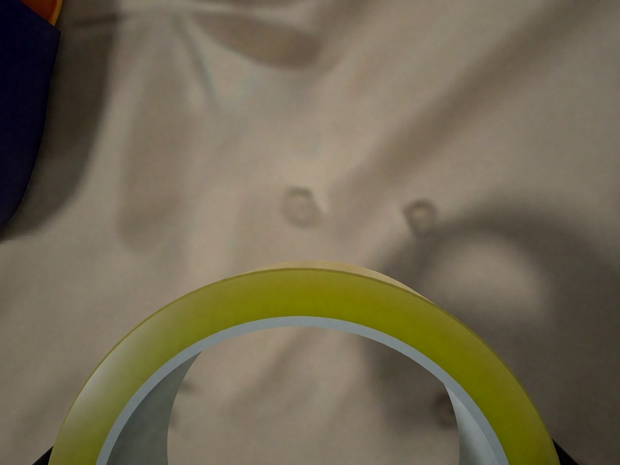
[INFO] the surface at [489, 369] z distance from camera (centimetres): 9
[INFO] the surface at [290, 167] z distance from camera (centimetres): 25
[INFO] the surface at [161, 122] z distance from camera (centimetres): 25
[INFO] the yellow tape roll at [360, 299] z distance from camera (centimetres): 10
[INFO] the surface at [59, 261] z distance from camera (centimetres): 25
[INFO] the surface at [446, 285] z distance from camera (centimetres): 25
